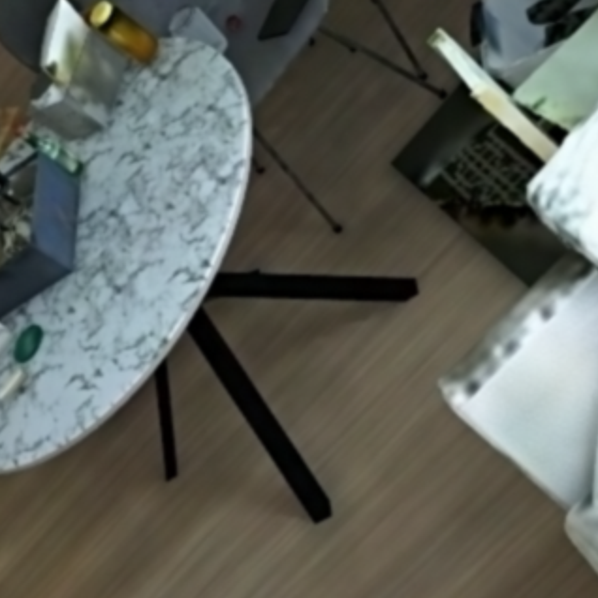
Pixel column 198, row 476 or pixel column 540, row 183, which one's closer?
pixel column 540, row 183
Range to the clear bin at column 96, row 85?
around 2.80 metres
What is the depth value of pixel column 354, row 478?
around 2.87 metres
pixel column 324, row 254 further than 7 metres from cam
nope
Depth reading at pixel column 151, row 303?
around 2.38 metres
